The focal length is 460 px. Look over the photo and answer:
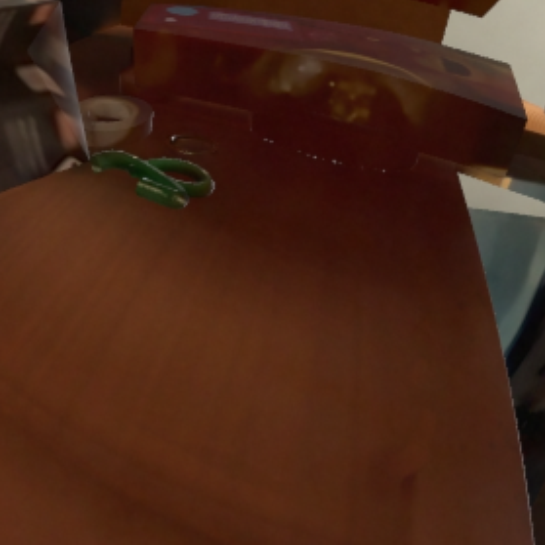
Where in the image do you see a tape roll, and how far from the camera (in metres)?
(102, 133), 0.234 metres

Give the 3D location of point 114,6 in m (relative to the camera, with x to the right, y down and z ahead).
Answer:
(-0.182, -0.279, 0.426)

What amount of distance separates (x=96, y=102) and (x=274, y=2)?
24.7 cm

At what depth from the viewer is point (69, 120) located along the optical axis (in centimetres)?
19.4

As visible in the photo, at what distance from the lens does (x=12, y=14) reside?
0.486 feet

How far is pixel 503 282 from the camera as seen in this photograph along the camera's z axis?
36.2cm

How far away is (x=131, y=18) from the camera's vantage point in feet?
1.45

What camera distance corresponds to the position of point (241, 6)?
0.41 meters

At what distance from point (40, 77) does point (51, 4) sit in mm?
34

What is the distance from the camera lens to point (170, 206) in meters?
0.20

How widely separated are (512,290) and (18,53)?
1.236 feet

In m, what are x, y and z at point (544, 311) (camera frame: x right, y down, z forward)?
(0.216, 0.040, 0.329)

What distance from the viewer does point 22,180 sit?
0.20 meters

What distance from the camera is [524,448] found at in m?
0.37
